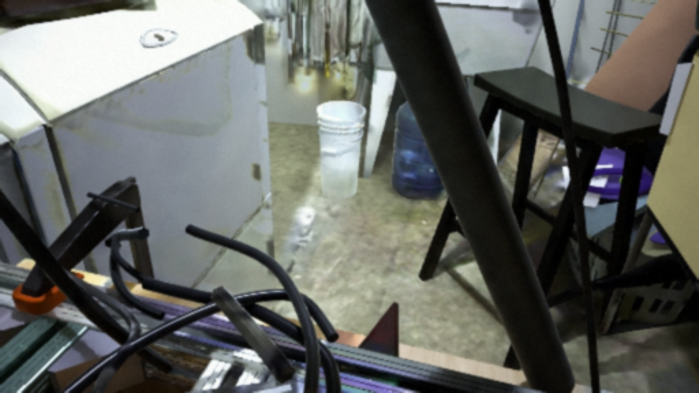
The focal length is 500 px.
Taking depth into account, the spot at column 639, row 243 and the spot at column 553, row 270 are 20.6 centimetres apart.
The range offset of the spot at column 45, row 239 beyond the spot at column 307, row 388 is 39.1 centimetres.
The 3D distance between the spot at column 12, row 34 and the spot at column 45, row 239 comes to 27.1 centimetres.
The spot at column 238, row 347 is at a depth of 31.7 centimetres.
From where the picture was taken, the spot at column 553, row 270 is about 126.3 centimetres away.
